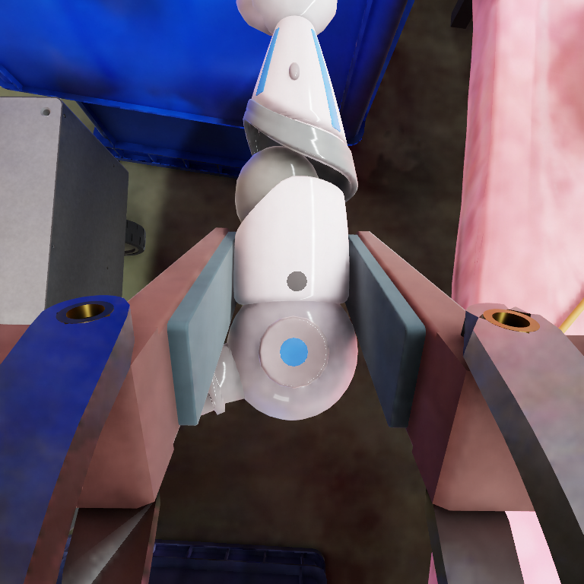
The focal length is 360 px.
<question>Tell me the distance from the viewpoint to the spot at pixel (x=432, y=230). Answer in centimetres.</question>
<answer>about 85 cm</answer>
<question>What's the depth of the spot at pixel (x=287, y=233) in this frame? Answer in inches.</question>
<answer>about 3 in</answer>
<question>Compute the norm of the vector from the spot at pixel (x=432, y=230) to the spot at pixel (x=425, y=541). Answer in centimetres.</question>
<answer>about 69 cm</answer>
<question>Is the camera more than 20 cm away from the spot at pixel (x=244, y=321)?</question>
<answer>no</answer>
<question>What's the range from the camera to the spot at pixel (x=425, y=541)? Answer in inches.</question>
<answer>about 30 in</answer>
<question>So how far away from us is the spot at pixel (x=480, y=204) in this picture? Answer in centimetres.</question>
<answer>about 16 cm</answer>
